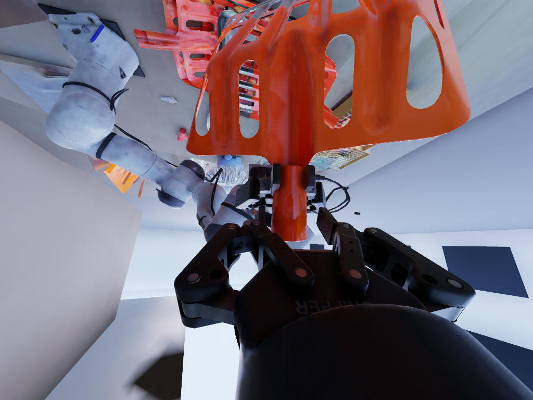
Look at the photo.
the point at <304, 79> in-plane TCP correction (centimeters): right: 1.1 and up: 12.9
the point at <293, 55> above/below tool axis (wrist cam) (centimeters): up: 15.4
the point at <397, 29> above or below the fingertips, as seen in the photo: above
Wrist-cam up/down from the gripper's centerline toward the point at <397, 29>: up
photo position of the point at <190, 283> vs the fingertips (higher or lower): lower
